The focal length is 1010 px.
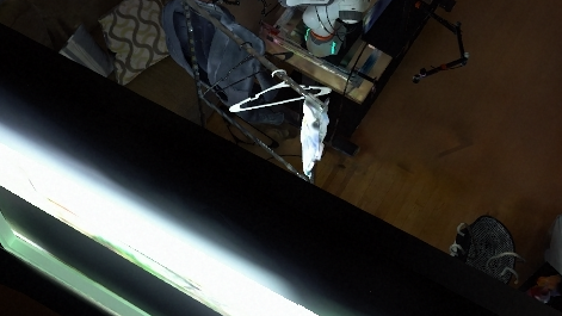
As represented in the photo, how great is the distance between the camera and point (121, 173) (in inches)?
105.94

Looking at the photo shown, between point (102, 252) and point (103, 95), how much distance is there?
1632mm

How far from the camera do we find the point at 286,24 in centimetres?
502.4

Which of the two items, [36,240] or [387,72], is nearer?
[36,240]

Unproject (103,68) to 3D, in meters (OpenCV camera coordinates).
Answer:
(-0.901, -0.454, 5.129)

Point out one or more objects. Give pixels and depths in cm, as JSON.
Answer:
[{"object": "clothes rack", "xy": [193, 5], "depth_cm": 396.7}, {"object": "patterned pillow", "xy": [136, 28], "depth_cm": 507.6}, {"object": "shiny cloth", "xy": [309, 148], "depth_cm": 388.4}]

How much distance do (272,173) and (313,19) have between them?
235.2 centimetres

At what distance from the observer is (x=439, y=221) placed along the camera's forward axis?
17.534 feet

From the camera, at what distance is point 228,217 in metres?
2.531

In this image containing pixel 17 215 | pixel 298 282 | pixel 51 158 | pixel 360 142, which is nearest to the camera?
pixel 298 282

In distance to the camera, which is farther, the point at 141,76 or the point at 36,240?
the point at 141,76

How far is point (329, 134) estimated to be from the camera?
5.438 m

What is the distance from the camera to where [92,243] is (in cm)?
387.6

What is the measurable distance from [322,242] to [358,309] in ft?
1.123

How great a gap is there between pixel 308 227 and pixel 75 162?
33.02 inches

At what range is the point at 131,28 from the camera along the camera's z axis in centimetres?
507.2

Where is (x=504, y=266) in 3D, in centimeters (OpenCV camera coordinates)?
(107.6, 52.4, 484.2)

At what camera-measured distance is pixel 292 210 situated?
2.261m
